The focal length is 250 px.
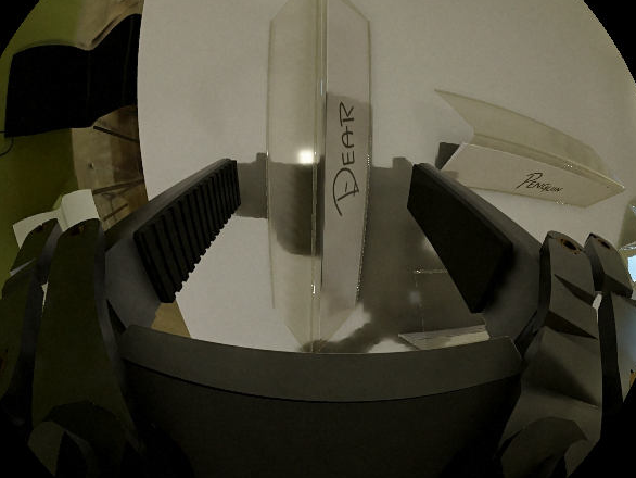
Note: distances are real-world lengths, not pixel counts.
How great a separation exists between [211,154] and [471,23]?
205mm

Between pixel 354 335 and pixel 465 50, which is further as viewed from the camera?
pixel 354 335

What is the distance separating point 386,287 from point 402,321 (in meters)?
0.037

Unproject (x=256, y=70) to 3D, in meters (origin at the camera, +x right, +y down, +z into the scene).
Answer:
(-0.037, -0.101, 0.120)

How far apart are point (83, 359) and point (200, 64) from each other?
0.560 feet

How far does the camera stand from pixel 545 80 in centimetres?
10.6

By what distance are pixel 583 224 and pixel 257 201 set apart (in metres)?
0.313

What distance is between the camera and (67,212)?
68.5 cm

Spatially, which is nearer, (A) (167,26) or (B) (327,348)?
(A) (167,26)

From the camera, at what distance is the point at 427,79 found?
0.119 m

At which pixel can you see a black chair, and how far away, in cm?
(99, 88), 63.8 cm

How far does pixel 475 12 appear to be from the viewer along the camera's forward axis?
0.309 feet

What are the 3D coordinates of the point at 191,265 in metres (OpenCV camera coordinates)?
(-0.035, 0.008, 0.062)

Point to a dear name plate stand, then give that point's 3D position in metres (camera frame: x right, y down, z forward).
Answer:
(330, 227), at (0.006, -0.005, 0.115)

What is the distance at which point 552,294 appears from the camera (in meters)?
0.019

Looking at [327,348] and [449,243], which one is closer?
[449,243]

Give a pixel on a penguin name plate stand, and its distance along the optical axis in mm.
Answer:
(509, 148), 89 mm

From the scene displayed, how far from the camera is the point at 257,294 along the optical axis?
175 millimetres

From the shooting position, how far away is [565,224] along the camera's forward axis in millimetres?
147

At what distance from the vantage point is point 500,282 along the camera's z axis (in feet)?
0.142
